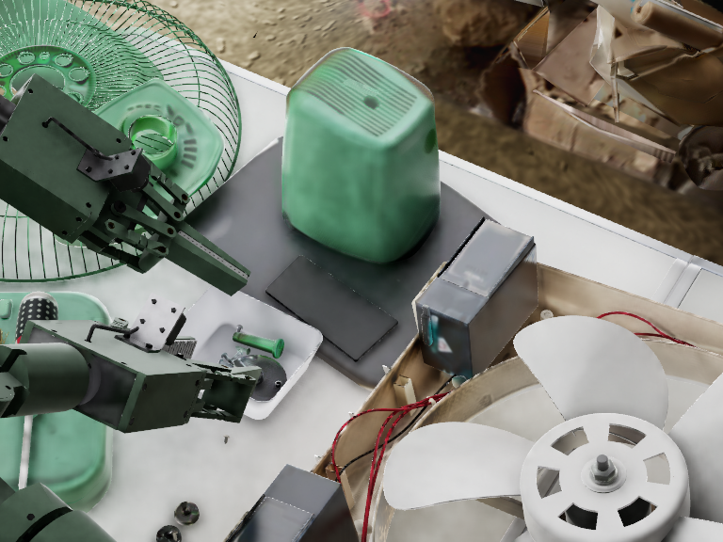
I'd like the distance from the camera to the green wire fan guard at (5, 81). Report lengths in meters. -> 1.47
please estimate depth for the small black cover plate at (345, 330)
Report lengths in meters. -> 1.35
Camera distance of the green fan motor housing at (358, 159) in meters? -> 1.33
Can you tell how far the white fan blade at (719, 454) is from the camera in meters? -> 1.10
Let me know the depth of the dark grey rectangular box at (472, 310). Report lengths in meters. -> 1.22
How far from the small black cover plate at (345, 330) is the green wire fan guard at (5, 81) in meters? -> 0.39
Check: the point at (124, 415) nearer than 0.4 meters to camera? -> No
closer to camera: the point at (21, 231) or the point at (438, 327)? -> point at (438, 327)
